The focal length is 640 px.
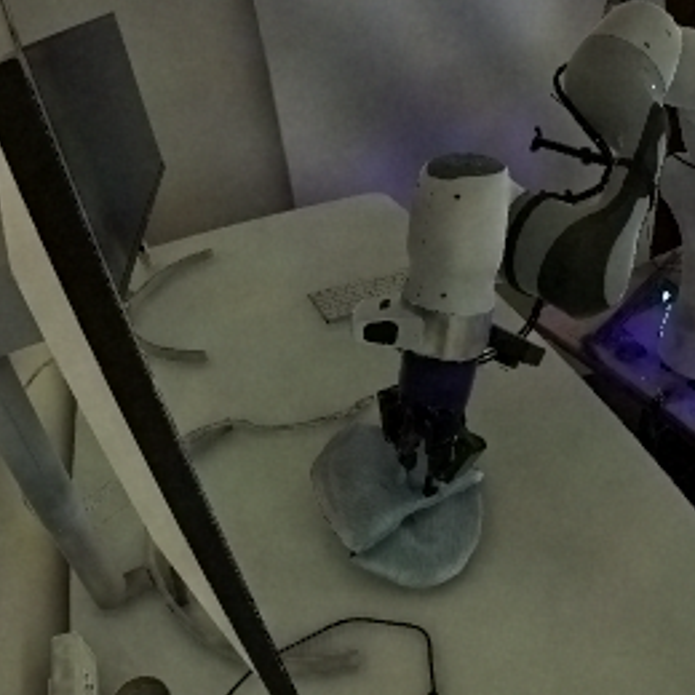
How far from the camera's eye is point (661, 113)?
0.58 m

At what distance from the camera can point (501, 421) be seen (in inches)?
32.79

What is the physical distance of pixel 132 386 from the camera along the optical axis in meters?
0.20

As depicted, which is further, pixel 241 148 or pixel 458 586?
pixel 241 148

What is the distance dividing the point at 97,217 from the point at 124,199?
16.4 cm

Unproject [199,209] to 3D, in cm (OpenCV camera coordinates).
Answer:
(-38.4, -37.3, 166.1)

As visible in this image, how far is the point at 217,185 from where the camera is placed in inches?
64.73

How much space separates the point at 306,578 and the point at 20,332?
39.2 cm

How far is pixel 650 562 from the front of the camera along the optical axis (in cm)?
62.1

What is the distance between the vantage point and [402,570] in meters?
0.62

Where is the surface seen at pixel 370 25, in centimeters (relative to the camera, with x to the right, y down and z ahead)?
(7.4, -81.5, 149.7)

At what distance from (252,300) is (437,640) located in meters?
0.75

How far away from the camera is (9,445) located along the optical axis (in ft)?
1.61

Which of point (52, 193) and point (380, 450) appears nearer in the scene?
point (52, 193)

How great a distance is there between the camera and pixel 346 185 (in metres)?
1.71

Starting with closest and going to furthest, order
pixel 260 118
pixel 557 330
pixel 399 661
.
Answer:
pixel 399 661, pixel 557 330, pixel 260 118

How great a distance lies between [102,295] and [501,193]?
41.8 cm
